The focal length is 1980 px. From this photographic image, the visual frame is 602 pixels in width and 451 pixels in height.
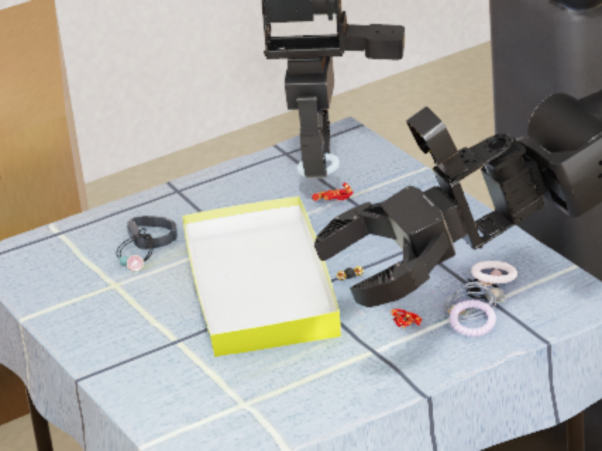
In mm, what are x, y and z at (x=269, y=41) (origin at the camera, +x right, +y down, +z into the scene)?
(-39, -233, 2516)

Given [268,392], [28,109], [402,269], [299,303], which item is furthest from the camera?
[28,109]

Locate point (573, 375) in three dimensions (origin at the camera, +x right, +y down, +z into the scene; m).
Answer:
(0.319, 0.176, 2.328)

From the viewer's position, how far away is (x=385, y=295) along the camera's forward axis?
6.853 ft

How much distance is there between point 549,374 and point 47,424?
2.439 feet

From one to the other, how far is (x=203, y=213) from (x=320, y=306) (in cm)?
24.4

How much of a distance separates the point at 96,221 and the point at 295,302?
35.3 cm

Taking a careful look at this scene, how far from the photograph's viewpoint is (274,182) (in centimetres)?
267.1

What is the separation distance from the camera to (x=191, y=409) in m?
2.234

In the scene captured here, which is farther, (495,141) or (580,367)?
(580,367)

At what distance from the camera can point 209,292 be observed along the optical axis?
2444 mm

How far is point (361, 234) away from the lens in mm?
2192

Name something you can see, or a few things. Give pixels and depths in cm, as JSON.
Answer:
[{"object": "shallow rectangular box", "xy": [254, 260], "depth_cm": 250.1}, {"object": "purple spiral hair tie", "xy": [478, 303], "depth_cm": 233.8}, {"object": "black fitness band", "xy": [167, 240], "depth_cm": 254.8}, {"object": "pink spiral hair tie", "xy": [494, 279], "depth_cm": 238.7}, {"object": "black hair tie", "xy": [133, 262], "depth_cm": 250.3}]

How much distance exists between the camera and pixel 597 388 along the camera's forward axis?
2357 mm

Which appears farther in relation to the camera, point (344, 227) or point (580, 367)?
point (580, 367)

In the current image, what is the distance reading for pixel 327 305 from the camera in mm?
2396

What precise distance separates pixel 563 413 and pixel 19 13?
4.540 ft

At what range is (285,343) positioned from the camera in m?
2.328
